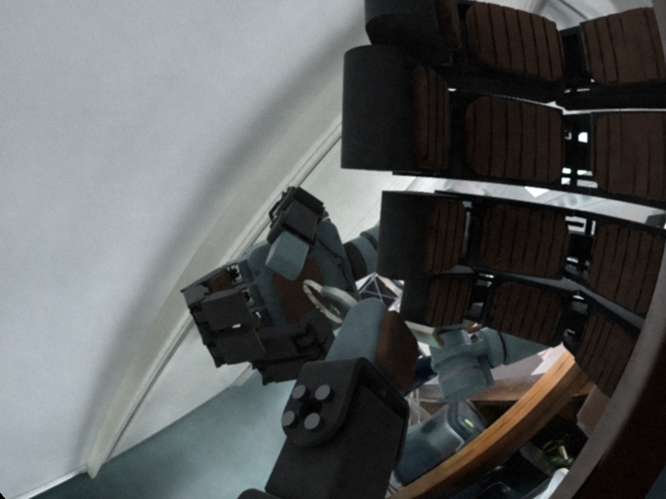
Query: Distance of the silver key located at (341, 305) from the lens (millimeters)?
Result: 120mm
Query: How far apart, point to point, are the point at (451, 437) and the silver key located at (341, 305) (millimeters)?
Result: 1958mm
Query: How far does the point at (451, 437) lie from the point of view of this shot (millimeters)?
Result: 1494mm
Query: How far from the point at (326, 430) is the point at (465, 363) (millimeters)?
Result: 430mm
